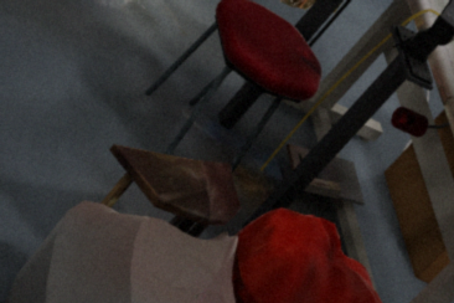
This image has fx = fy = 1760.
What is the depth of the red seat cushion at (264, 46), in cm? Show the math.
Actual span ~ 34.8 cm
Edges: (215, 9), (318, 86)
Span in pixels = sqrt((318 - 215)**2 + (86 - 9)**2) = 129 px
Depth = focal length * actual span / span in pixels = 1760 * 34.8 / 129 = 474.8 cm
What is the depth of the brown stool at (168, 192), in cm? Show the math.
Actual span ~ 31.8 cm
Edges: (116, 184), (240, 205)
Span in pixels = sqrt((240 - 116)**2 + (205 - 184)**2) = 126 px
Depth = focal length * actual span / span in pixels = 1760 * 31.8 / 126 = 444.2 cm
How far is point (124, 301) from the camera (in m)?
3.823
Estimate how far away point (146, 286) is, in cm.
388.2
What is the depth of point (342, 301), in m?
4.384
